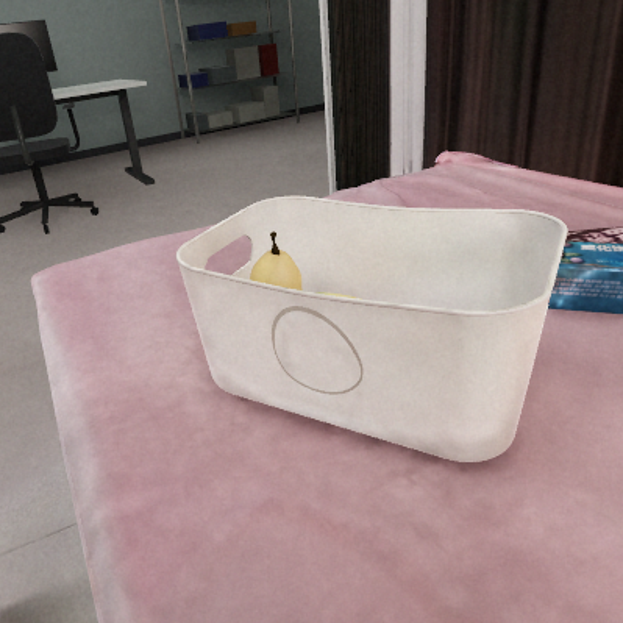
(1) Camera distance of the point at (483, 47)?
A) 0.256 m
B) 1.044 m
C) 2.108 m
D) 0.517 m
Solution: B
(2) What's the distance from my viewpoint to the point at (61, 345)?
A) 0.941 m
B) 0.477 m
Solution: B
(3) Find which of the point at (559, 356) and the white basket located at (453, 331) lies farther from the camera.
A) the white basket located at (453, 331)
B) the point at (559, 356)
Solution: B
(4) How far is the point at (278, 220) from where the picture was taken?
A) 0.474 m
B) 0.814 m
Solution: A
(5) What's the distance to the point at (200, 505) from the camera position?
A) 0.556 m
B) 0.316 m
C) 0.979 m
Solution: B
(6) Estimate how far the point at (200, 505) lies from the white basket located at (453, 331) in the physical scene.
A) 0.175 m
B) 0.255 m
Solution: A
